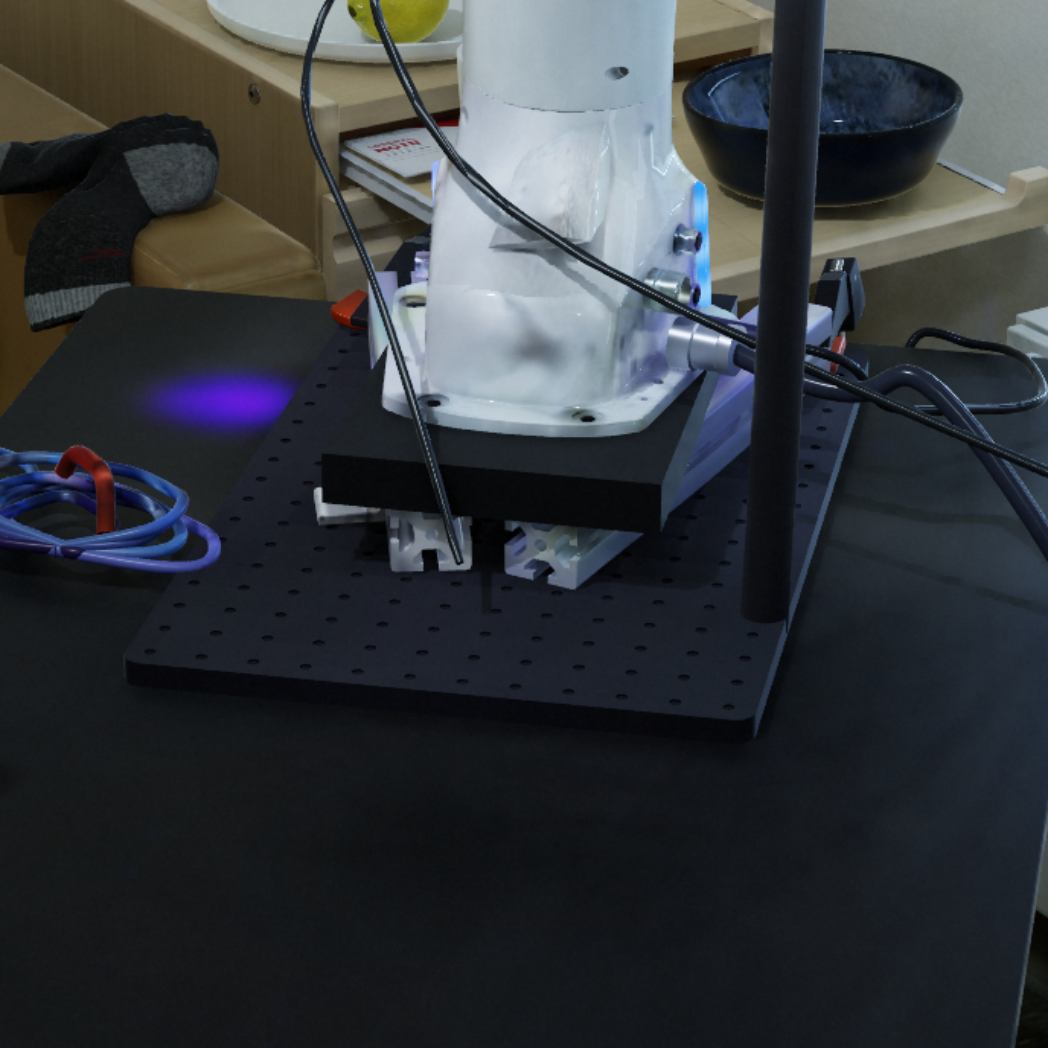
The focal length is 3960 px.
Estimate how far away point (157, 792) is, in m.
1.785
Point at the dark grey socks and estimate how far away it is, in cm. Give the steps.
Position in the image: (95, 232)
Edges: (32, 234), (219, 169)
Size in the image = sqrt((219 - 32)**2 + (234 - 169)**2) = 198 px
Physical size ~ 12.8 cm
Distance = focal length * physical size / size in the image = 3960 * 12.8 / 198 = 256.0 cm
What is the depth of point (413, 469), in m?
1.946
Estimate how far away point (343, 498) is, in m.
1.957
